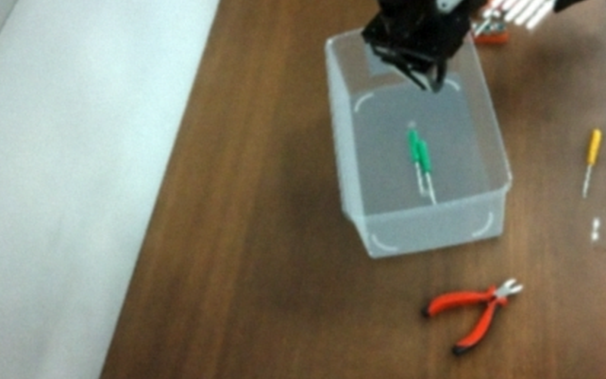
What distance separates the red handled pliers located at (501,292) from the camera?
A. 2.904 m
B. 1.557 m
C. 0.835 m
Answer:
C.
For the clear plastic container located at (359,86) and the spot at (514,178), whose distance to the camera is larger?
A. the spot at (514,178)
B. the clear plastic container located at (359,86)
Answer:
B.
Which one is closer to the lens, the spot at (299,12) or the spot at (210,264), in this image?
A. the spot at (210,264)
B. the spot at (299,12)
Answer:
A.
